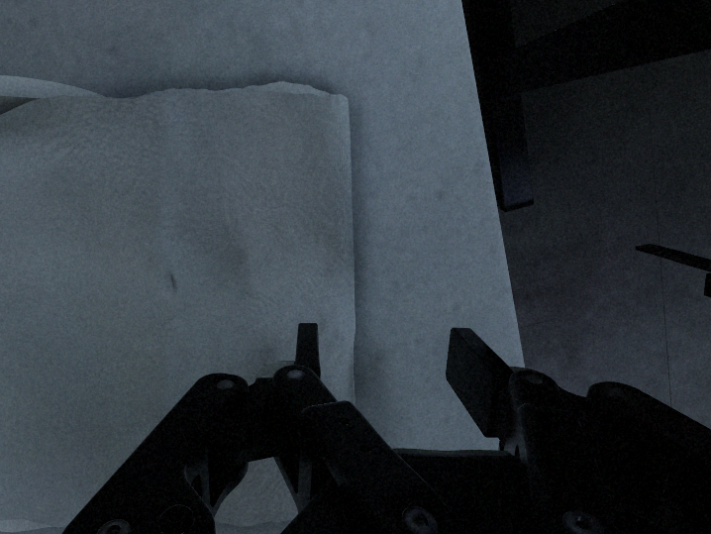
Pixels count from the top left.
the spot at pixel x=445, y=288 less than 40 millimetres from the end effector fingertips nope
the spot at pixel x=248, y=479 less than 300 millimetres from the end effector fingertips yep
the spot at pixel x=260, y=241 less than 100 millimetres from the end effector fingertips yep
